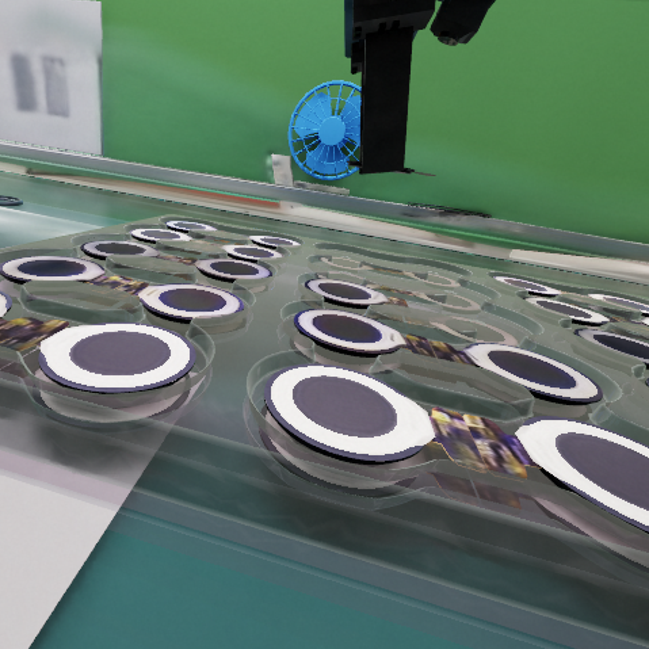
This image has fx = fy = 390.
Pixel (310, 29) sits 62.4 centimetres from the camera.
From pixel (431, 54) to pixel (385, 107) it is 50.9 centimetres.
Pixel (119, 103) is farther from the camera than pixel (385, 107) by 43.9 centimetres.
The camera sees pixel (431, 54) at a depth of 63.3 centimetres.
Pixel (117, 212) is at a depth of 50.5 centimetres.
